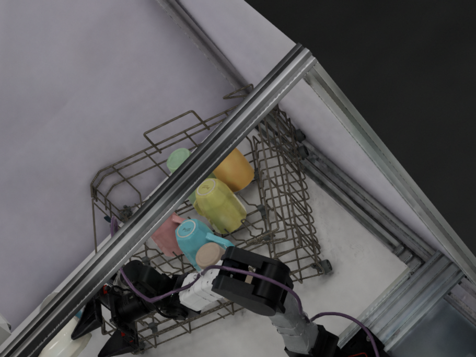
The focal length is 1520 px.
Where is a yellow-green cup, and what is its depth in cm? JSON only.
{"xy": [208, 193], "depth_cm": 332.9}
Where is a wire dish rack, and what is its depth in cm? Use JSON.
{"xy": [325, 266], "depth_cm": 322.1}
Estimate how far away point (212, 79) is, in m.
3.590
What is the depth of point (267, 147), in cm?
353.2
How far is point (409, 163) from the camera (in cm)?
428.5
